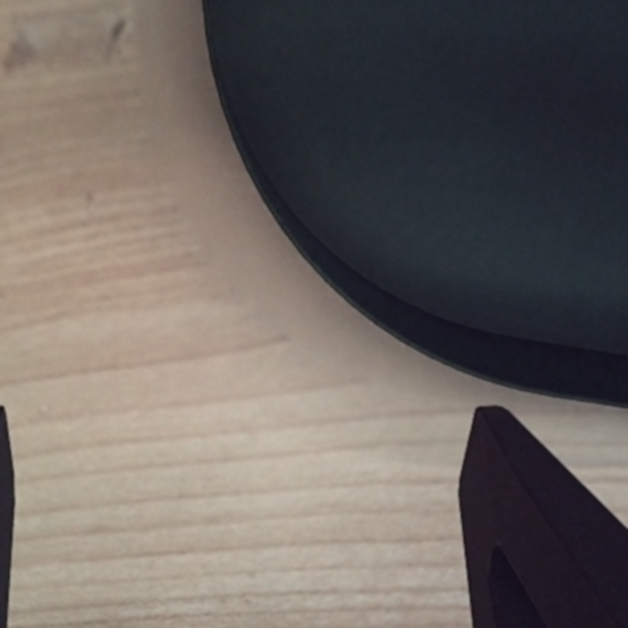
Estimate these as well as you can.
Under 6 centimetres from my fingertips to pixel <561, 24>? no
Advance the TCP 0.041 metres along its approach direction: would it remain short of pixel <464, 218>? yes
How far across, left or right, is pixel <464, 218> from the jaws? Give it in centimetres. right by 4.9 centimetres
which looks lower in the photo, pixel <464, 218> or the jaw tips the jaw tips
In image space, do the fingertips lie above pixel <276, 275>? no
